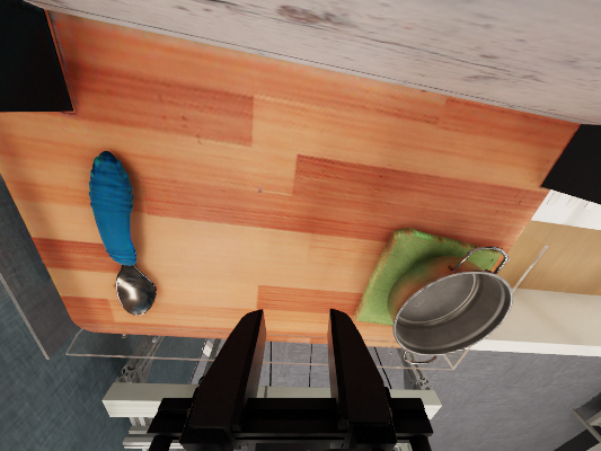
Next: depth of the surface at <177, 325> minus depth of the surface at <265, 267>.
3.0 cm

Next: depth of the silver metal container seen at <427, 318> minus depth of the green cloth seen at <400, 254>.
3.7 cm

Next: depth of the surface at <382, 206> minus depth of the surface at <439, 65>.
8.8 cm

